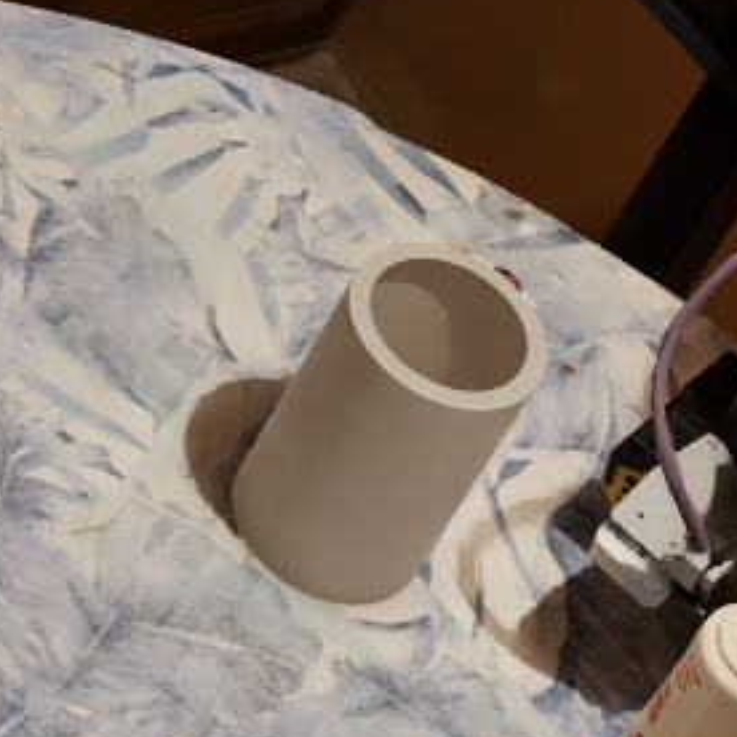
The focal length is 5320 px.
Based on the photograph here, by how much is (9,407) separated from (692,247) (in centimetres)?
54.8

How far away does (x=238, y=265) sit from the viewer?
256.9 centimetres

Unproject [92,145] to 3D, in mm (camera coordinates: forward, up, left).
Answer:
(2583, 108, 134)

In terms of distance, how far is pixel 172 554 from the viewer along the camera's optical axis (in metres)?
2.433

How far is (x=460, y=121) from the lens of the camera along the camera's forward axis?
374.7cm

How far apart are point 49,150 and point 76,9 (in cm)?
105.6

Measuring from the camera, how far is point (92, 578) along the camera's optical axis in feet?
7.890

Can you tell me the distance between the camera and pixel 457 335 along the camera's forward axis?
2442mm

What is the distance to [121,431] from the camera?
2470 millimetres

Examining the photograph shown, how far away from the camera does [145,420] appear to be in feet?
8.136

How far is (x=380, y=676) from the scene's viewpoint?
2434 mm

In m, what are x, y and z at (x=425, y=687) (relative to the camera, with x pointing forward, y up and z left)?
(2.441, -0.147, -0.026)

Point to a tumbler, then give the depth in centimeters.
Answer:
(412, 343), 245.5 centimeters
